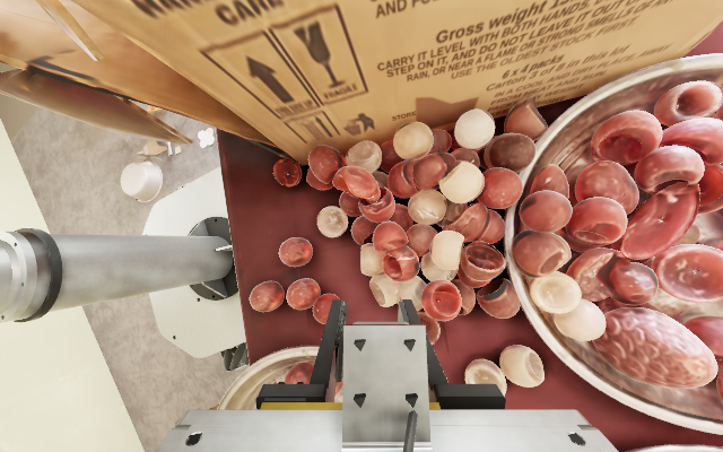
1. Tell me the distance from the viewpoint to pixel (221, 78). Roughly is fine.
14 cm
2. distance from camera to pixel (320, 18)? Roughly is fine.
12 cm
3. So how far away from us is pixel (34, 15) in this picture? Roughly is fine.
14 cm
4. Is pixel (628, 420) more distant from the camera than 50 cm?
no
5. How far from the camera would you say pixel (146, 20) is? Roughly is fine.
10 cm
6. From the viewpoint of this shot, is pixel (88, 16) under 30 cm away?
yes
